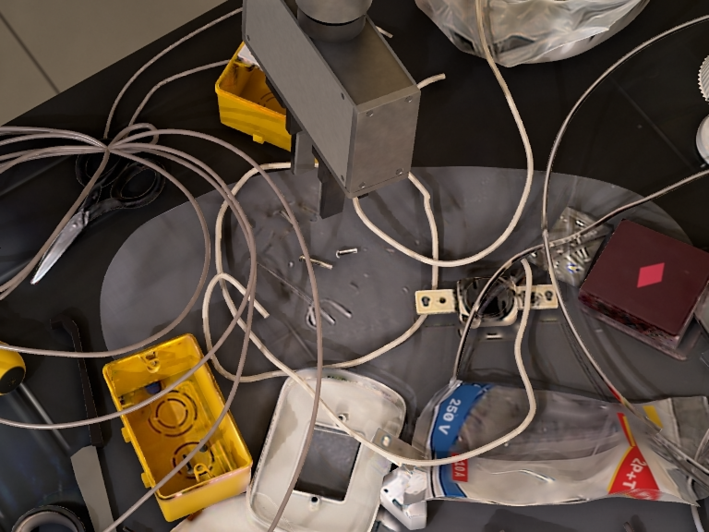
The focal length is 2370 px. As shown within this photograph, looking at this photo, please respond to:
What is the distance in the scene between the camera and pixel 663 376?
1.591 metres

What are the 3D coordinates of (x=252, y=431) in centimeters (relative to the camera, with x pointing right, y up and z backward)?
(-6.7, -11.0, -156.8)

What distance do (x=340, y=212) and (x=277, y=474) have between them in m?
0.206

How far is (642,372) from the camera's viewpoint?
5.223 ft

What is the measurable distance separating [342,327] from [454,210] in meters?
0.121

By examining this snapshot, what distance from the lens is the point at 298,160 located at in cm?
158.9

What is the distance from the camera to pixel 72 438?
1.567m

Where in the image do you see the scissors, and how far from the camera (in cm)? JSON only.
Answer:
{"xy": [90, 211], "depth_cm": 164.3}

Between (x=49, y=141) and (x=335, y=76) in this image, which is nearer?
(x=335, y=76)

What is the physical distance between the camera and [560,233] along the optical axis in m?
1.641

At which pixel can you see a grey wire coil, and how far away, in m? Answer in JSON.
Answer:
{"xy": [128, 149], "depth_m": 1.653}

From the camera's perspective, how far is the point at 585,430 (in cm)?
155.6

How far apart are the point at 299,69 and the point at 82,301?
252 millimetres

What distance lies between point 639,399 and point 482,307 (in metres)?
0.122

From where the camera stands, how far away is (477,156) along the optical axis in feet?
5.506

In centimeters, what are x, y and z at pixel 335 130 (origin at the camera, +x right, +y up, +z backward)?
(-1.2, 8.3, -146.1)

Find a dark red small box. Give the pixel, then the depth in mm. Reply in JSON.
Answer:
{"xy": [654, 287], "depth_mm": 1604}

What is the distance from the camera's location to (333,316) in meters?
1.612

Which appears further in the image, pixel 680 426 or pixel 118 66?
pixel 118 66

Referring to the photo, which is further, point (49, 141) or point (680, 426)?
point (49, 141)
